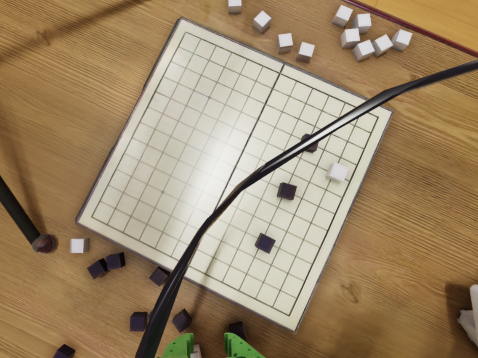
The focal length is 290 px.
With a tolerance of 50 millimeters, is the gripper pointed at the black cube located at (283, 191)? no
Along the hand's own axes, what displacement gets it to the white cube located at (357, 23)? 126 millimeters to the right, then 238 millimeters up, then 27 millimeters forward
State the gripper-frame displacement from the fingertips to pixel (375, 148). 132 millimeters to the right, then 132 millimeters up, then 21 millimeters forward
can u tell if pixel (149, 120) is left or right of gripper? left
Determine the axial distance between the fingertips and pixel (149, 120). 25 millimeters
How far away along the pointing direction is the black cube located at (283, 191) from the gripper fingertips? 13 millimeters
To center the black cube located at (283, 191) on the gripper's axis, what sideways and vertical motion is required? 58 millimeters to the right, then 98 millimeters up
